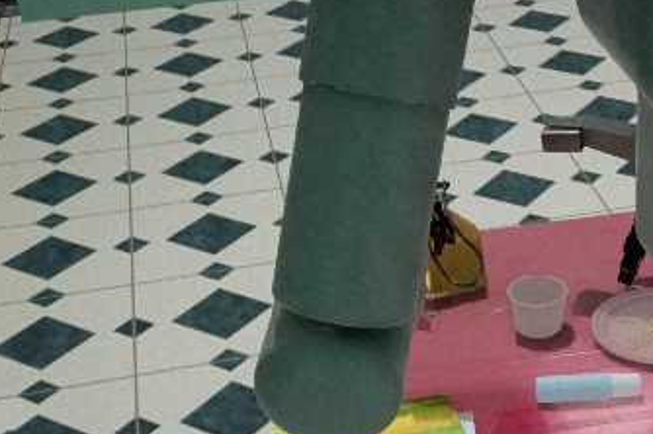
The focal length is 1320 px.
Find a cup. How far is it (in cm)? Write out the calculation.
Position in the image: (532, 302)
Endpoints: (512, 306), (563, 306)
Size in pixels = 563 - 512 = 51 px
True size ≈ 5.5 cm
Distance from the camera = focal length × true size / size in pixels = 1320 × 5.5 / 51 = 142.4 cm
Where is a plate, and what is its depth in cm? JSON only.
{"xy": [644, 302], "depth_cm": 149.3}
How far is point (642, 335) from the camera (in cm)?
143.4
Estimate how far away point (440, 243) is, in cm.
125.7
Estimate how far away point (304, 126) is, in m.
0.725
